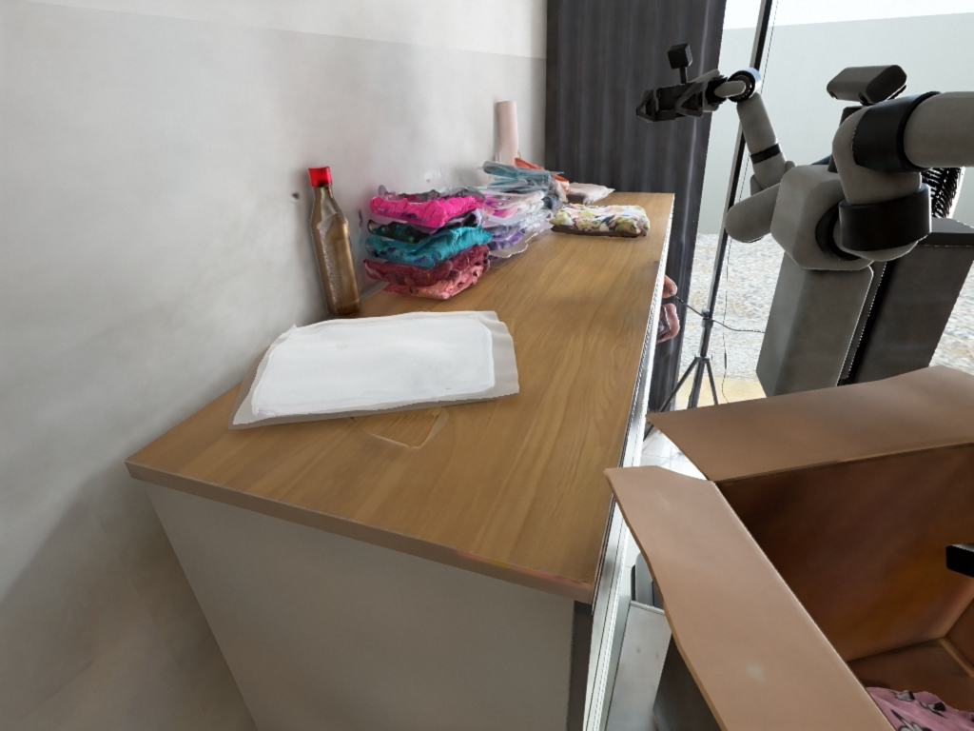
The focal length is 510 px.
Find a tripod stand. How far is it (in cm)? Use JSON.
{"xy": [694, 392], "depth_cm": 209.5}
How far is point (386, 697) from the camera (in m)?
0.578
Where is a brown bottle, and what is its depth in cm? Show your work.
Position in the image: (334, 261)
Edge pixels: (321, 187), (347, 315)
Size in the image = √((347 - 321)² + (315 - 187)²) = 131 px
True size ≈ 19.8 cm
Depth = focal length × true size / size in the image = 510 × 19.8 / 131 = 77.1 cm
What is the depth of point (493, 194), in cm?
126.3
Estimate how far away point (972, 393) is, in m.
0.523
